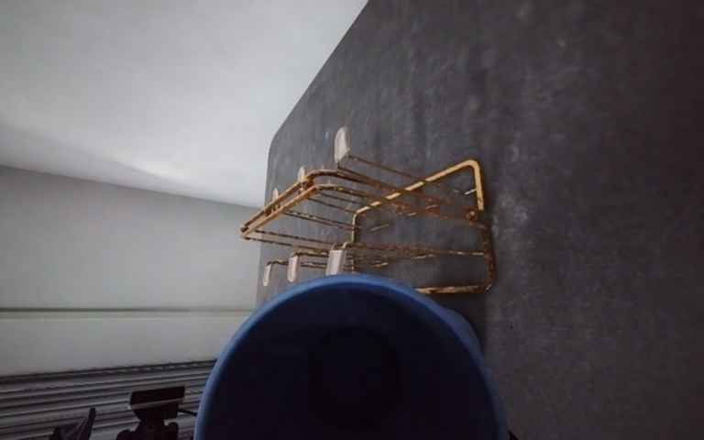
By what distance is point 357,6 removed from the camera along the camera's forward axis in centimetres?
59.3

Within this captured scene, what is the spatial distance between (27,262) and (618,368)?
1.679 metres

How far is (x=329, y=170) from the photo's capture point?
8.28 inches

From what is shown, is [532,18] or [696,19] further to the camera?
[532,18]

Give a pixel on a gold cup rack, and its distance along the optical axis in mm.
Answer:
(334,258), 235 mm

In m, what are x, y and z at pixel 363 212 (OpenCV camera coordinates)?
(0.018, -0.012, 0.478)

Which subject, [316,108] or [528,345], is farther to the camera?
[316,108]

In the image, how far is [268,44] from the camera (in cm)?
67.3

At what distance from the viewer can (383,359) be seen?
183 millimetres

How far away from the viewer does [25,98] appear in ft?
2.722

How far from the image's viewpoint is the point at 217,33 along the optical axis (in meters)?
0.646

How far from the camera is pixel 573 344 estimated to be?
0.218 meters

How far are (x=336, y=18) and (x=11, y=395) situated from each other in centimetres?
154.9

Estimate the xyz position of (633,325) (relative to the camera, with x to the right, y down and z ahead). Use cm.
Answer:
(17.5, 6.6, 19.2)

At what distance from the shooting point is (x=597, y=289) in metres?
0.211

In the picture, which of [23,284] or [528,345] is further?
[23,284]

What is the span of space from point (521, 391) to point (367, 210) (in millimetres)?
293

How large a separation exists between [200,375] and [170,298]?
1.167 ft
